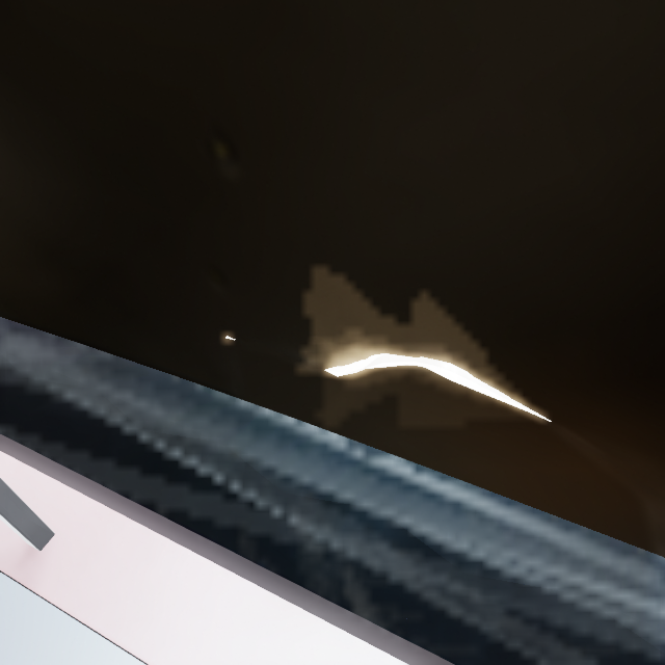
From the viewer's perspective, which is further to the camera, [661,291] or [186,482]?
[186,482]

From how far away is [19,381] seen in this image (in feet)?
0.78

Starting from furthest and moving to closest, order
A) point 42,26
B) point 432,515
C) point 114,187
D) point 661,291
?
1. point 432,515
2. point 114,187
3. point 42,26
4. point 661,291

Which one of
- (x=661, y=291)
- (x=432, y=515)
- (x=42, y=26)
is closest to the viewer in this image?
(x=661, y=291)

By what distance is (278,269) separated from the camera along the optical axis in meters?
0.15

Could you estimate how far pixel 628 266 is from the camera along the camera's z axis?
4.02 inches

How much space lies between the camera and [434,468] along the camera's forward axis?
196 mm

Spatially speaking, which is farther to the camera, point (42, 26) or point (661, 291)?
point (42, 26)

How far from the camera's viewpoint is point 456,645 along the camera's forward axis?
0.16 m

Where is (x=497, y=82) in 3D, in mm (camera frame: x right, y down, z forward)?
(28, -42, 89)

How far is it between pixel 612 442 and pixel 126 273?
0.17 m

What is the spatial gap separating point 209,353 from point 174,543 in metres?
0.85

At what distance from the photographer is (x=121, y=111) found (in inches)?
5.31

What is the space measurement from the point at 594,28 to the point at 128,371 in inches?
8.57

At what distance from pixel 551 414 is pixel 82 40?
152 millimetres

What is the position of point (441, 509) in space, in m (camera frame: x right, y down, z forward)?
(0.038, 0.063, 0.187)

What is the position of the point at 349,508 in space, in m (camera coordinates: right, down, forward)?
(0.006, 0.063, 0.189)

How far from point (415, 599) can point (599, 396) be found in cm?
8.7

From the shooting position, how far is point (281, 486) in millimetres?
196

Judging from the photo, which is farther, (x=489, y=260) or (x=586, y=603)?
(x=586, y=603)

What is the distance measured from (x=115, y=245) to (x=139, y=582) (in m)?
0.88

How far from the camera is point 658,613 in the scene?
160 millimetres

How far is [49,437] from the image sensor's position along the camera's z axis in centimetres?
21.6
